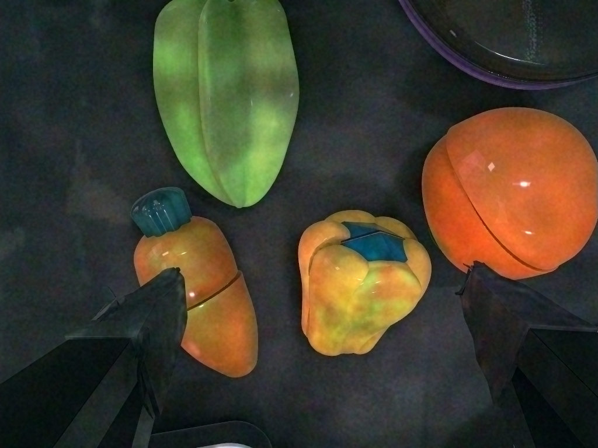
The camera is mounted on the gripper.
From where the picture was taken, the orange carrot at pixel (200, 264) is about 19.5 cm away.
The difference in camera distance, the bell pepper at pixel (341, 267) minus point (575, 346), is 9.4 cm.
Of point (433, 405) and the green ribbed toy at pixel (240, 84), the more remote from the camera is point (433, 405).
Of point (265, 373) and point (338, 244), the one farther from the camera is point (265, 373).
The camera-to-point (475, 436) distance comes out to 25.8 cm.
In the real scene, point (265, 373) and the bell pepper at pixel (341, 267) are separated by 9.2 cm, point to point.
